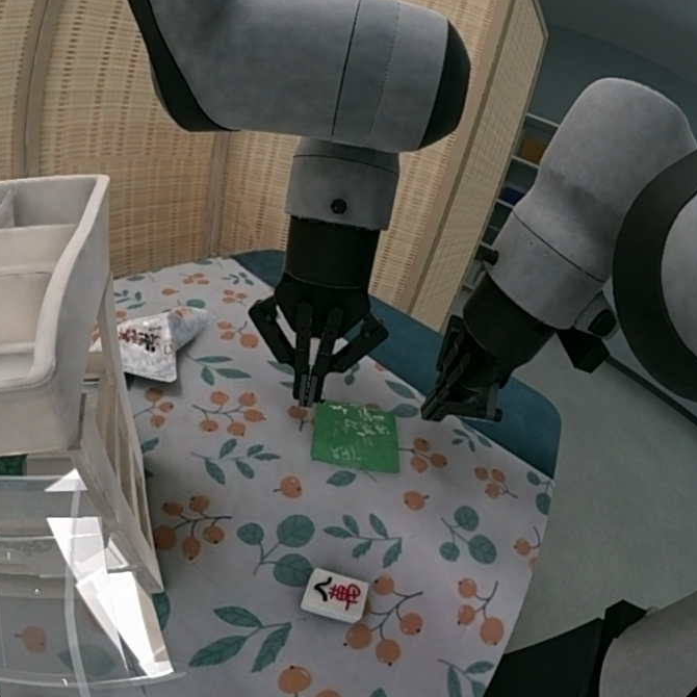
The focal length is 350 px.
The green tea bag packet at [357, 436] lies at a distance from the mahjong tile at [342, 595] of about 18 centimeters.
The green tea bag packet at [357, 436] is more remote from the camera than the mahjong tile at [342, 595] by 16 centimeters.
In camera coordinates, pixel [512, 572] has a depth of 27 centimeters.
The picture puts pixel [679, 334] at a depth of 8 centimeters.
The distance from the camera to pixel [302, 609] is 21 centimeters.
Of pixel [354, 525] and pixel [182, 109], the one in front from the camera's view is pixel [182, 109].
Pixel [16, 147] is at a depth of 29 centimeters.
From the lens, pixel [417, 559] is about 27 centimeters away.
